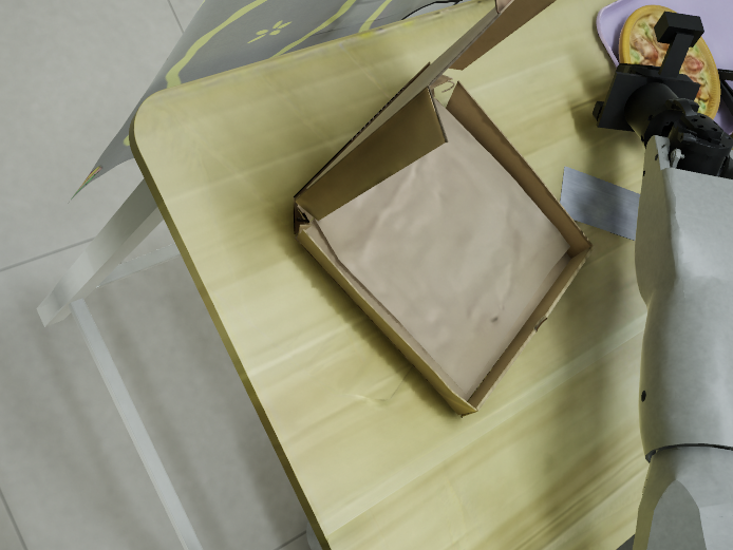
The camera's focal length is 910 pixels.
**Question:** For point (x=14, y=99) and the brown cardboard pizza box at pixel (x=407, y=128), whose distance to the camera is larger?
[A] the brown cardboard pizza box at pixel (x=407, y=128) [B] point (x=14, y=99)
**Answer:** B

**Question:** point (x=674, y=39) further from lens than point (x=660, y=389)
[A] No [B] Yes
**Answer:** B

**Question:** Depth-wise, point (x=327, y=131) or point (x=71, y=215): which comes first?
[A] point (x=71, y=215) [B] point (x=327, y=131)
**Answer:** B

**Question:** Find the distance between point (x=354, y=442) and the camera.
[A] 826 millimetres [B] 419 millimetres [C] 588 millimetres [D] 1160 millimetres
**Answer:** A

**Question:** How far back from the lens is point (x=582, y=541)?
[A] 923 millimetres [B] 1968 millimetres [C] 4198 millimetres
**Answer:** A

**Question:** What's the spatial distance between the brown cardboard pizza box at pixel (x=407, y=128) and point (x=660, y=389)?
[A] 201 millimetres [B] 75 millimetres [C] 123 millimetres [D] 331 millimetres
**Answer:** D

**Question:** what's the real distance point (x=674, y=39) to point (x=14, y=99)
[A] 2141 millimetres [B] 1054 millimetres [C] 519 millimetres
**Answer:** B

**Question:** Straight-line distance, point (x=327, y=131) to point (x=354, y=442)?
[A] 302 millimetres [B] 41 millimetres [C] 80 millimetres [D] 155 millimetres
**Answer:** A

